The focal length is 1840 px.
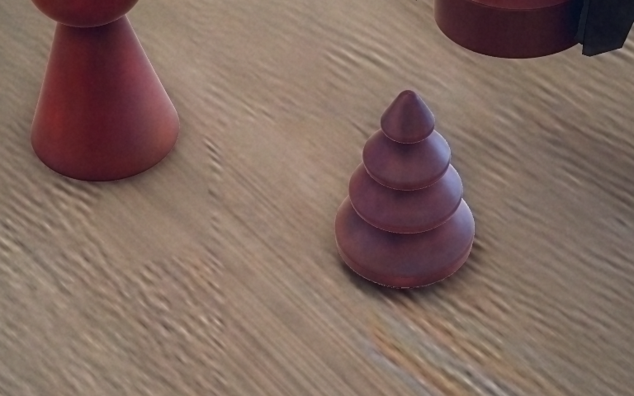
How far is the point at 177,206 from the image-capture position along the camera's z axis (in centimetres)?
47.4

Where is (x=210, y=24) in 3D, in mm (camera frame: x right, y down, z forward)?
(-31, -50, 527)

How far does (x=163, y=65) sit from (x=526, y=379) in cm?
14.7

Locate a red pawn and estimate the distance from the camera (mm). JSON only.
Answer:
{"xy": [90, 135], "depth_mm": 474}

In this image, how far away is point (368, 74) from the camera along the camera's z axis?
510mm

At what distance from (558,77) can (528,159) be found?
0.035 m

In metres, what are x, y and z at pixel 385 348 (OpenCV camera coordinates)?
(0.016, 0.036, 0.439)

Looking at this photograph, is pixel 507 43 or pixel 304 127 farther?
pixel 304 127

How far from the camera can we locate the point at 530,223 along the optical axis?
1.536ft

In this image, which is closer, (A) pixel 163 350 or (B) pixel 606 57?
(A) pixel 163 350

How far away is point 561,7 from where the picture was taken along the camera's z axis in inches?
17.24

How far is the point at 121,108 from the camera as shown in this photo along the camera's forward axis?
47.2 cm

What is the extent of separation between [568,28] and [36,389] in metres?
0.153

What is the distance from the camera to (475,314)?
446 mm

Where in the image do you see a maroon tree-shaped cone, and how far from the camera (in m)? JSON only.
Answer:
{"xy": [395, 223], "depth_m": 0.437}

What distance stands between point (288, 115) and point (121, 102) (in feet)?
0.164

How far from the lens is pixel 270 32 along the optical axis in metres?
0.524

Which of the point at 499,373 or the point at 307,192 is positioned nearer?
the point at 499,373

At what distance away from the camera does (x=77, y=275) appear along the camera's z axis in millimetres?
457
